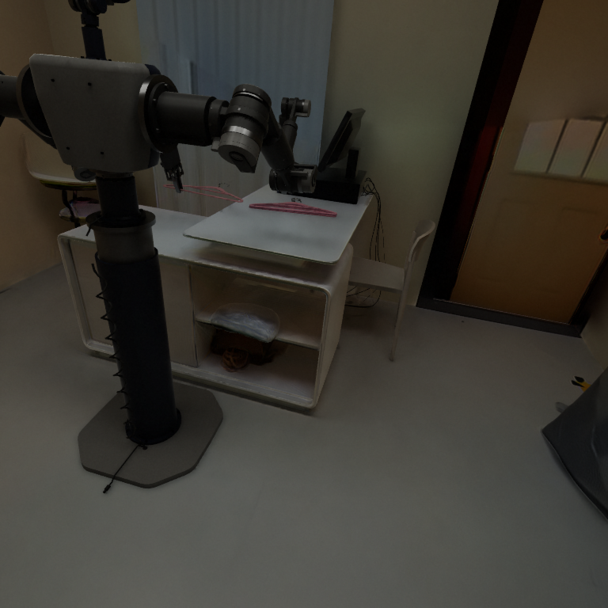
Prompt: I want to know how far pixel x=174, y=290 is from the white chair at pixel x=387, y=275. Reply in plain English.
Response: Pixel x=174, y=290 and the white chair at pixel x=387, y=275 sit about 1.1 m from each other.

Prompt: I'd like to know which is nearer the camera: the white chair at pixel x=387, y=275 or the small clear bag at pixel x=248, y=321. Reply in plain English.
Response: In this photo, of the white chair at pixel x=387, y=275 and the small clear bag at pixel x=248, y=321, the one closer to the camera is the small clear bag.

Prompt: How far off is pixel x=31, y=168 from whoever took this picture? Reply in plain English.
Response: The distance from the camera to pixel x=31, y=168 is 2.2 m.

Prompt: So how far away from us is pixel x=572, y=30 in this picture? Reply in plain English.
Response: Pixel x=572, y=30 lies at roughly 1.9 m from the camera.

Prompt: Depth to pixel x=409, y=248, please. Reply in plain English.
Response: In this image, the depth of pixel x=409, y=248 is roughly 2.1 m.

Prompt: Which is nearer in depth, pixel x=77, y=143 or pixel x=575, y=209? Reply in plain English.
Response: When pixel x=77, y=143 and pixel x=575, y=209 are compared by distance to the camera, the closer is pixel x=77, y=143.

Prompt: Give me the range from the camera to pixel x=127, y=287. Reply in plain English.
Response: The image puts pixel x=127, y=287 at a depth of 1.1 m.

